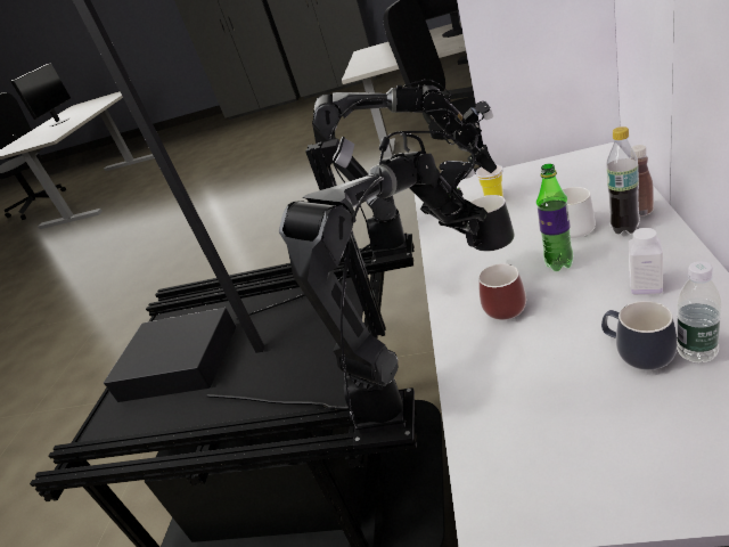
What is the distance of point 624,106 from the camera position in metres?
1.541

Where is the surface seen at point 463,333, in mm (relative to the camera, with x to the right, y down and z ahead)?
(201, 122, 1146)

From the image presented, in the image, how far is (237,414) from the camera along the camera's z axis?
1.233m

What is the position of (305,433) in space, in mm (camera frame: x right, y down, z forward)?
(-123, 336, 1178)

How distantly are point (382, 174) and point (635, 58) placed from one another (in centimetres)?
87.2

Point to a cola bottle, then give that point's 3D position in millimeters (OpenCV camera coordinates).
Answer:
(627, 219), at (577, -119, 1232)

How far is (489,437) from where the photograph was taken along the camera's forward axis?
0.919m

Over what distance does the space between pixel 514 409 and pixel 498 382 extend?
0.071 meters

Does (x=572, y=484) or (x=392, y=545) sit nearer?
(x=572, y=484)

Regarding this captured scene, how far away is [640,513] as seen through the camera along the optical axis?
750mm

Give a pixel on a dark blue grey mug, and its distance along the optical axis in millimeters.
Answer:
(648,324), 976 millimeters

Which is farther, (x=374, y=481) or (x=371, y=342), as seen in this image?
(x=374, y=481)

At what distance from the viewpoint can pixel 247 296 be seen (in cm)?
164.3

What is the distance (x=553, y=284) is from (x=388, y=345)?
130.1cm

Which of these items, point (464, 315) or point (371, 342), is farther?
point (464, 315)

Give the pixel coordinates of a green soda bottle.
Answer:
(551,194)

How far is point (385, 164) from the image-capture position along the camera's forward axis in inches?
36.37

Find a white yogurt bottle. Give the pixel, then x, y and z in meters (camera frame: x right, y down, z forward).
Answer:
(652, 255), at (0.529, -0.033, 1.032)

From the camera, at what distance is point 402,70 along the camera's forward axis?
290.2 centimetres

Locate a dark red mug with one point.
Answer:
(512, 294)

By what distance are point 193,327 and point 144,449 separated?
33.6 centimetres

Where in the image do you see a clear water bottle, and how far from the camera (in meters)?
(693, 336), 0.892 meters

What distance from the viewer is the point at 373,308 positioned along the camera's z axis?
1275 mm
